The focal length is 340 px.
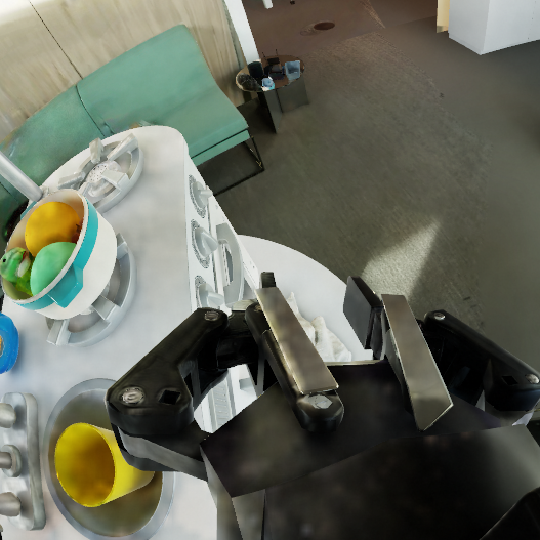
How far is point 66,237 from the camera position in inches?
11.13

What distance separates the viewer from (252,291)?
659 mm

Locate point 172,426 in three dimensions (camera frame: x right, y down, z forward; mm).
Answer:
(-24, 39, 75)

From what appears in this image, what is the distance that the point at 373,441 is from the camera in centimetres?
6.9

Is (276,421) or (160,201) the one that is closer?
(276,421)

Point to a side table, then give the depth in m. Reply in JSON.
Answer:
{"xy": [286, 83], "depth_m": 1.789}

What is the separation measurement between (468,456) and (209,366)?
0.098 m

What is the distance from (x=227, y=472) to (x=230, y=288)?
365 mm

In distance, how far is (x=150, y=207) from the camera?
0.363m

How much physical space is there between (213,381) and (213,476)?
0.180 ft

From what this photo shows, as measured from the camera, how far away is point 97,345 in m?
0.299

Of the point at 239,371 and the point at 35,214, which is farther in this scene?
the point at 239,371

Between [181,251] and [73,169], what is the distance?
290mm

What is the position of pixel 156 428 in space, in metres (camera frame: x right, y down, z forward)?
(-0.028, 0.040, 0.074)

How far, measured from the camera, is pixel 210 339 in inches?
4.41

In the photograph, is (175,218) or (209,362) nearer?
(209,362)

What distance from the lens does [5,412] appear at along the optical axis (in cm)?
25.0

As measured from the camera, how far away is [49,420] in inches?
10.70
